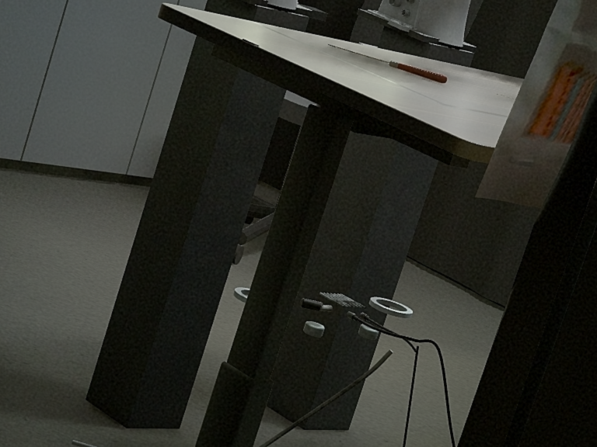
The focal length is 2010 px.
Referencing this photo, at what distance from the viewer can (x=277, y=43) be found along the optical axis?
3.25 metres

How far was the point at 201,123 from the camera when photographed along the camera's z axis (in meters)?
3.86

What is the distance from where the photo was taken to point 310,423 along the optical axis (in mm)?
4301

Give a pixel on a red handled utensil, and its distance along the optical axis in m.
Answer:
(420, 71), 3.429 m

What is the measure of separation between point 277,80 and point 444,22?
1081mm

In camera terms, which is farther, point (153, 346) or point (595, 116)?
point (153, 346)

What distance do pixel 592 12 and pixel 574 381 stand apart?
0.62 meters

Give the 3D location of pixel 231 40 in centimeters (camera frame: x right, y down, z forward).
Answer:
(-10.6, -28.9, 317.3)

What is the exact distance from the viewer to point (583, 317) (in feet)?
10.10

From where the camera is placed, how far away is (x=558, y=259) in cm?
298.2

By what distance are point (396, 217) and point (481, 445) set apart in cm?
128.1

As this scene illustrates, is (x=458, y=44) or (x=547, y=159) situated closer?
(x=547, y=159)

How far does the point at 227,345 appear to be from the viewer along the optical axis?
187.64 inches

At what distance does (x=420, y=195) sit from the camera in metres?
4.28

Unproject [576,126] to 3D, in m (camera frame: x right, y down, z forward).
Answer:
(0.403, -0.140, 2.921)

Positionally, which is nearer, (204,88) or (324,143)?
(324,143)

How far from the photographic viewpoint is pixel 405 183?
4231 mm

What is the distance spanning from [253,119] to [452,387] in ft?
4.60
